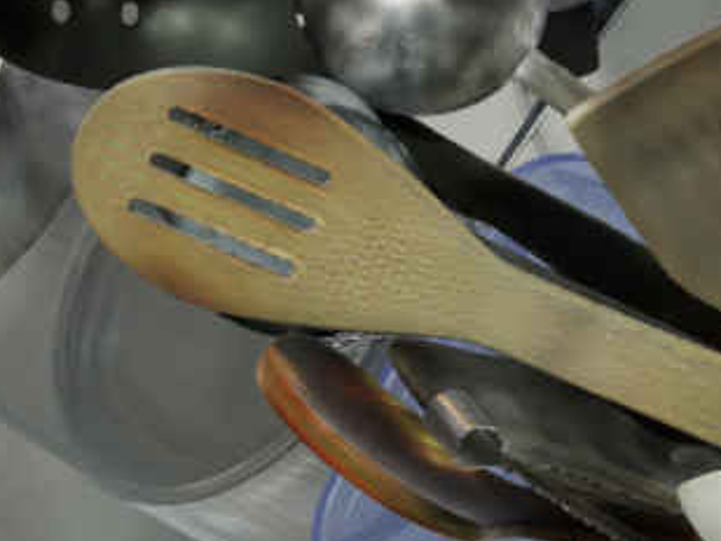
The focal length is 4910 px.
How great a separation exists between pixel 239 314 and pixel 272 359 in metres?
0.03

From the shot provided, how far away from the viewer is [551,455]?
4.038 ft

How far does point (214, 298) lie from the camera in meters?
1.27

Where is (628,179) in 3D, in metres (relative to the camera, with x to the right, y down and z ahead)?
(0.063, -0.021, 1.152)

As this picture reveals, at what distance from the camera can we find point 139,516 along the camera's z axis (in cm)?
166.1

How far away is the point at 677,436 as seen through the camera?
1362 mm

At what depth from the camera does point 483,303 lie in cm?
127.8

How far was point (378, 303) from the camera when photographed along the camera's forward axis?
127.7 centimetres

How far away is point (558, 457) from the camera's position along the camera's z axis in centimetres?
123.2

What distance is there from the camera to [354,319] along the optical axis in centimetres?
127.8

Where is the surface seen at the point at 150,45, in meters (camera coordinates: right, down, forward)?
(-0.056, -0.060, 1.321)

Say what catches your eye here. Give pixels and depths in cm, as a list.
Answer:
- wooden spatula [696,155]: 115.3 cm
- black slotted spoon [239,17]: 131.9 cm
- slotted wooden utensil [387,270]: 127.5 cm
